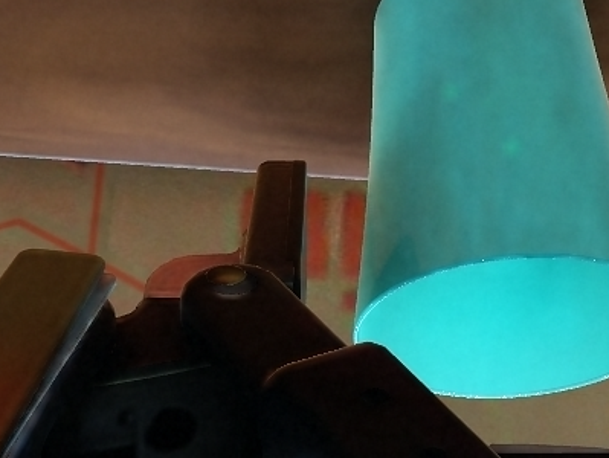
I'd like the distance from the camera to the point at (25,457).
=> 3.8 in
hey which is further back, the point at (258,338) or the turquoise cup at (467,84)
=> the turquoise cup at (467,84)
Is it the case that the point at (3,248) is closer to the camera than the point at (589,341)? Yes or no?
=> no
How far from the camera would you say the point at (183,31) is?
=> 8.0 in
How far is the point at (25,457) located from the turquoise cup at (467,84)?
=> 3.7 in
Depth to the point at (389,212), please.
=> 6.3 in
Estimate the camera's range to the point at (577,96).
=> 6.5 in
